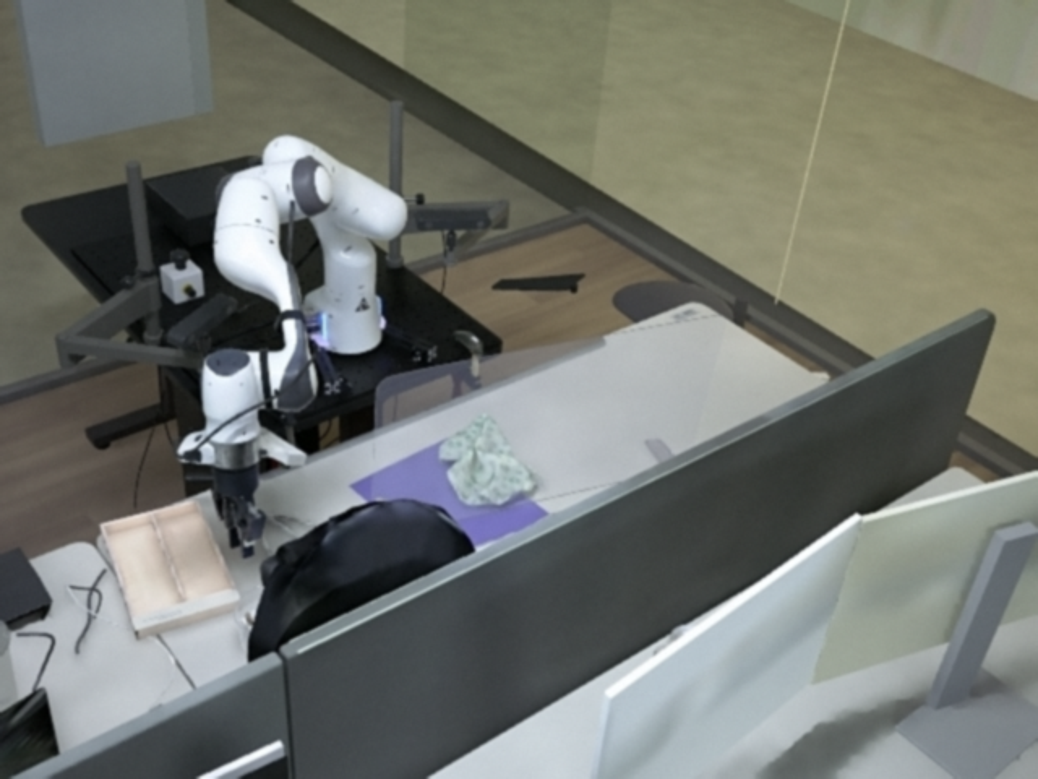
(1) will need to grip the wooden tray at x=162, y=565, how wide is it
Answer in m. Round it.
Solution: 0.2
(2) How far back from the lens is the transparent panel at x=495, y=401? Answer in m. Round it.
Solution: 2.2
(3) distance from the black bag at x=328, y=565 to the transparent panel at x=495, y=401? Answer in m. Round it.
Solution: 0.7
